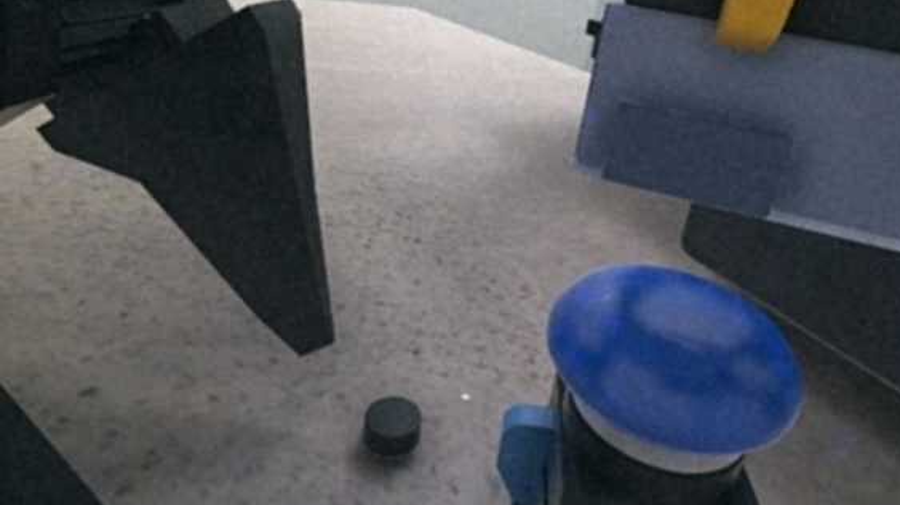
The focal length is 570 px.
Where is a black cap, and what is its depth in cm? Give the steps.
Pixel: (387, 419)
Edges: (391, 396), (391, 458)
Size in pixels = 458 - 396 = 62 px
Real size ≈ 1.5 cm
Depth = focal length × real size / size in pixels = 570 × 1.5 / 62 = 13.8 cm
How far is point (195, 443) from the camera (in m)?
0.14
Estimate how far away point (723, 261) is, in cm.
20.9
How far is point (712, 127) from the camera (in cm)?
6.2
